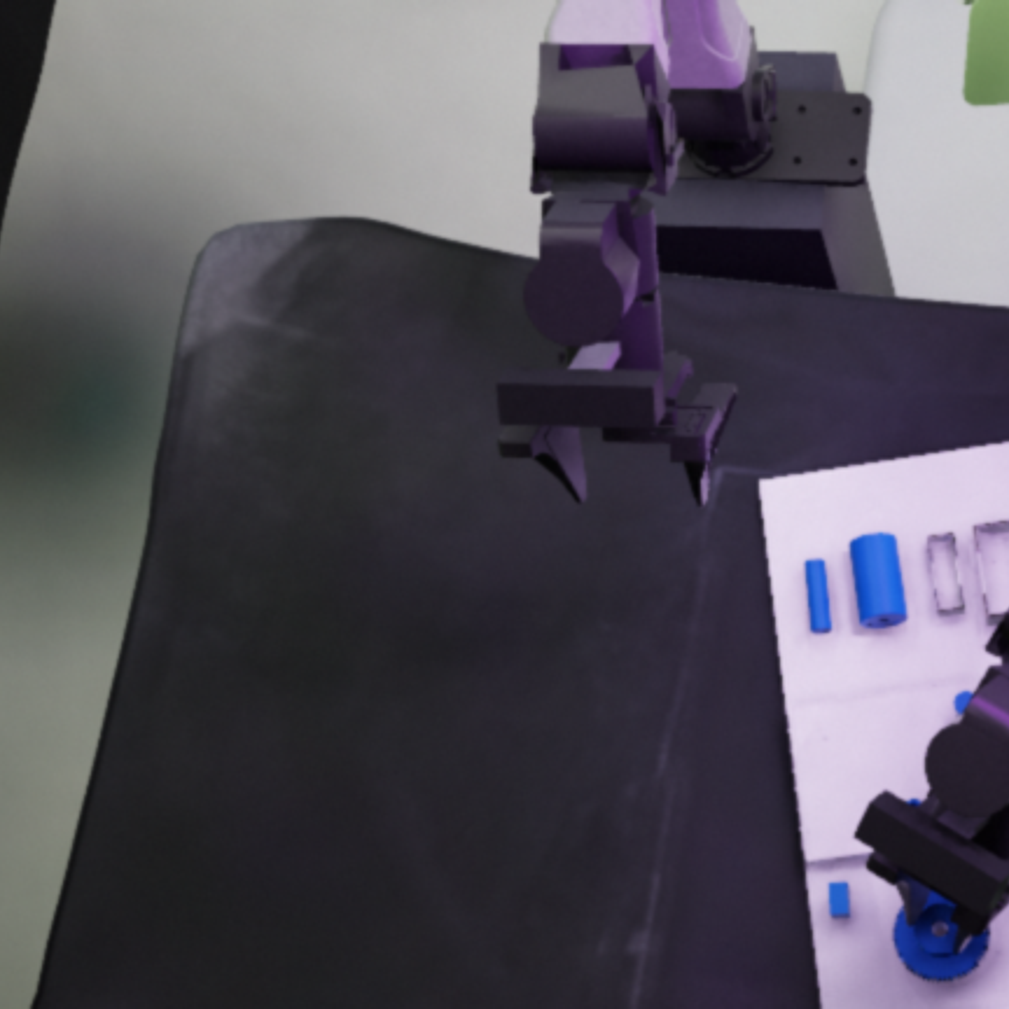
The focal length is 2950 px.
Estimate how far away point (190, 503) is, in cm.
208.9
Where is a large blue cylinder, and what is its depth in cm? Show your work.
Location: (865, 552)
Edge pixels: (871, 532), (884, 627)
Size in the image = sqrt((884 - 871)^2 + (627 - 532)^2) = 96 px
True size: about 6.4 cm
Depth = focal length * true size / size in the image = 2950 * 6.4 / 96 = 196.7 cm
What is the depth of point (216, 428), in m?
2.106
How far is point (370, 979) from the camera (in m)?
1.967
